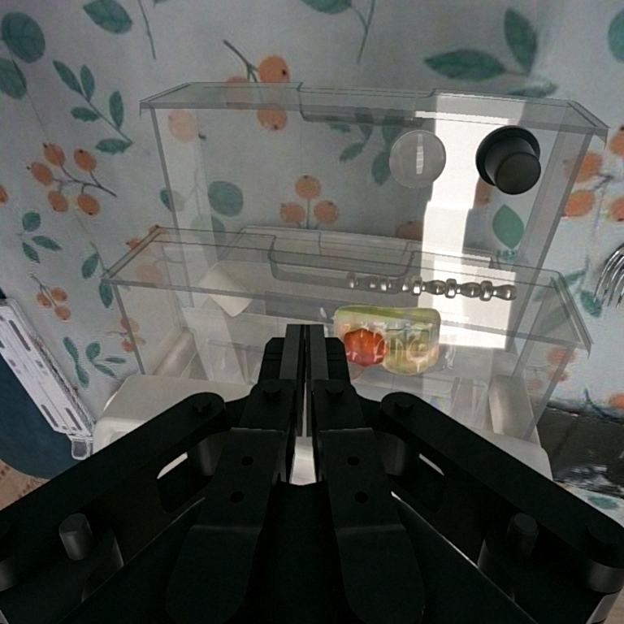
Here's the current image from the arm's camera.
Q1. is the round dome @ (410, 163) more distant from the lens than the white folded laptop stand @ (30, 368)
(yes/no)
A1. no

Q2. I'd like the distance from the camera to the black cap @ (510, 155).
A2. 204 mm

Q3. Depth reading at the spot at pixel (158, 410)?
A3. 209 mm

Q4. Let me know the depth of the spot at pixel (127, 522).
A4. 96 mm

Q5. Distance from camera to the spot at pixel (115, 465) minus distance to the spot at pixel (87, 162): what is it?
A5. -276 mm

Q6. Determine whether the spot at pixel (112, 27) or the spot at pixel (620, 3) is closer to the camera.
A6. the spot at pixel (620, 3)

